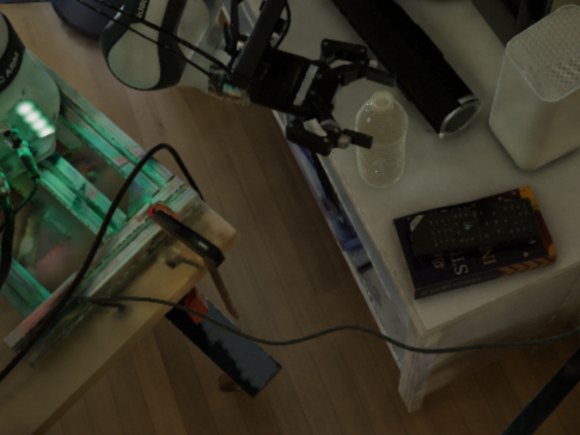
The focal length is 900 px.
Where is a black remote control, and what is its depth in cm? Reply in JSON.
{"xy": [433, 230], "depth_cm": 115.1}
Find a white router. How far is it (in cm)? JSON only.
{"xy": [567, 91], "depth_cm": 107.1}
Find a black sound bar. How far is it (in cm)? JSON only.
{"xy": [451, 95], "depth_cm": 121.0}
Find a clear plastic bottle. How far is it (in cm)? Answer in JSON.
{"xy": [390, 152], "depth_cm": 113.5}
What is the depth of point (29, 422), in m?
0.999
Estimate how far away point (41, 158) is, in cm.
107.4
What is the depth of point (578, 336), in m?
1.776
